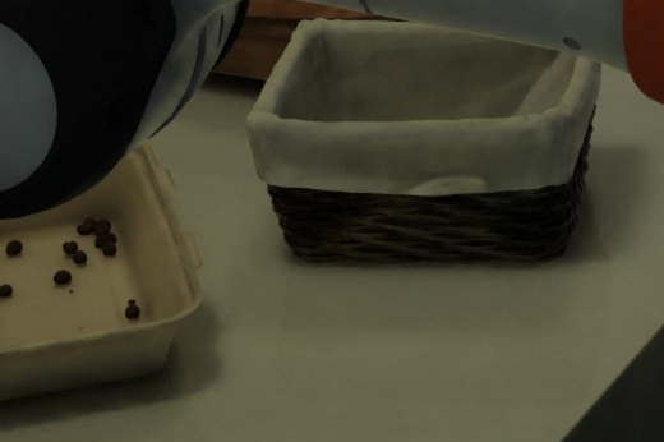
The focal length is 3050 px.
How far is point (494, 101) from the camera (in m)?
1.79
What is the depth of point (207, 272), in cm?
171.6
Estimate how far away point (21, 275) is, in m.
1.73
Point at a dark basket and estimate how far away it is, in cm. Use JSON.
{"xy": [415, 109], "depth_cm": 180.0}
